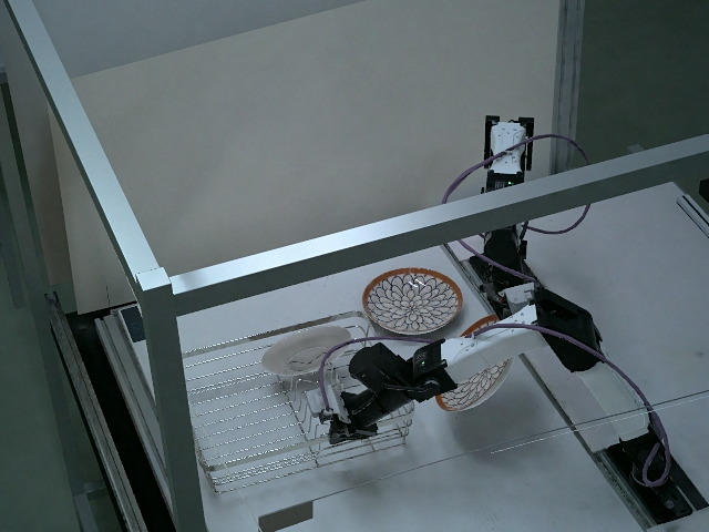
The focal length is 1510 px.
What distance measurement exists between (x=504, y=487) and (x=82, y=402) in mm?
842

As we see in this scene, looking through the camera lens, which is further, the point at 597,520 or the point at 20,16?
the point at 597,520

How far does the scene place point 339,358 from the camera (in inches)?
118.38

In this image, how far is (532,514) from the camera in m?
2.672

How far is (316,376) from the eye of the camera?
9.739 feet

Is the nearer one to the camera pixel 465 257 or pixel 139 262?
pixel 139 262

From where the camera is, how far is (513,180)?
8.677 ft

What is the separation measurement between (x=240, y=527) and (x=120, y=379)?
0.495 metres

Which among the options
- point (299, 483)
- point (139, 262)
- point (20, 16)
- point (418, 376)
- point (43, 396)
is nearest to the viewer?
point (139, 262)

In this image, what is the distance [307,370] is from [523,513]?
20.47 inches

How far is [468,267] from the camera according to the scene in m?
3.220

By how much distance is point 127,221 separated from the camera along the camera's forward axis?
1620 millimetres

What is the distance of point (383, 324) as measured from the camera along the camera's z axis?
120.25 inches

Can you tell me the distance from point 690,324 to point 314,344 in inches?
30.86

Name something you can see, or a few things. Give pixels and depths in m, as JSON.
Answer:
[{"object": "silver wire dish rack", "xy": [300, 446], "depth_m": 2.670}, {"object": "plate", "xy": [434, 302], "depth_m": 3.119}]

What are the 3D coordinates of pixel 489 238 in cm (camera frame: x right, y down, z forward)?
(23.0, -4.6, 257.8)

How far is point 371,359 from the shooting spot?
2520mm

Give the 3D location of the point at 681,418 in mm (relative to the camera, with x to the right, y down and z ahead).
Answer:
(614, 286, 2836)
